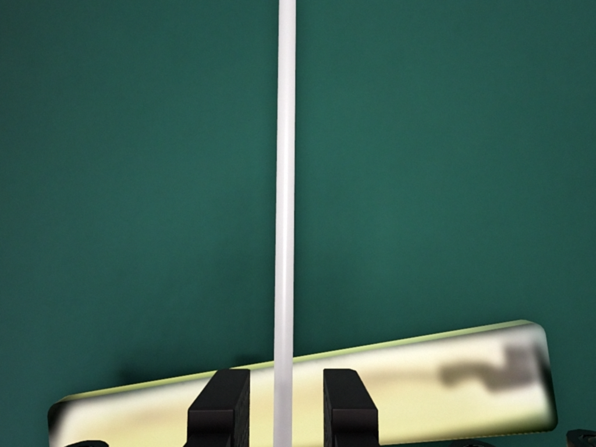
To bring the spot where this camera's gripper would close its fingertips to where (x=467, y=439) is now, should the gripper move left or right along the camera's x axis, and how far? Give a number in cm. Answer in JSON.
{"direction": "right", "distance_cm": 2.6}

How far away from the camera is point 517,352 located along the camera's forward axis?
0.253 feet

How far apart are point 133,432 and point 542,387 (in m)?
0.103

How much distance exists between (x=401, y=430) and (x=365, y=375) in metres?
0.016

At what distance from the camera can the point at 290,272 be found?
0.075 m

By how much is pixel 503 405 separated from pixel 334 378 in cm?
4.9

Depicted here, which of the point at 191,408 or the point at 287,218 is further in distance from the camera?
the point at 287,218

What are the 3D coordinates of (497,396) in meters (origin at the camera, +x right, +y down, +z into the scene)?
(0.050, 0.043, 0.076)

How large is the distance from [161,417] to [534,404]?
9.3cm

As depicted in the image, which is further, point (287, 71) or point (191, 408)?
point (287, 71)

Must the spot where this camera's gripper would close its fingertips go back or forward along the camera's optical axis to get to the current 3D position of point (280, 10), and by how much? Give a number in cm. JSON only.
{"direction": "forward", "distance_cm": 1.8}

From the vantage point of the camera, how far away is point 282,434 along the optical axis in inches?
2.80

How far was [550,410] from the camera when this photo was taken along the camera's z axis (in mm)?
76

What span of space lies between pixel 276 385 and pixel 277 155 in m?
0.057

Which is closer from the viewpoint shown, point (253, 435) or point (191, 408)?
point (191, 408)

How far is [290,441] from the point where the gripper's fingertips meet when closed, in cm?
1.3

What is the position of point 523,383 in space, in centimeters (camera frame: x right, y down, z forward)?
(5.7, 4.0, 7.6)

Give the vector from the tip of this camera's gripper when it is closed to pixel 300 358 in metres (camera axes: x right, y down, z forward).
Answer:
(0.003, -0.006, 0.015)

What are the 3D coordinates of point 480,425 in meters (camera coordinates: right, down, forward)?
(0.045, 0.050, 0.075)

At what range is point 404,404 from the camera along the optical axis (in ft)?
0.249

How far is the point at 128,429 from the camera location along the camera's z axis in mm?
76

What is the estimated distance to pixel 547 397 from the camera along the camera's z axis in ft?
0.250

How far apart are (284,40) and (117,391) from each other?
0.101 meters

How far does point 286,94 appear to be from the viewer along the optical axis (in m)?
0.079

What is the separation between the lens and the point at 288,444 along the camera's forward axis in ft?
0.234
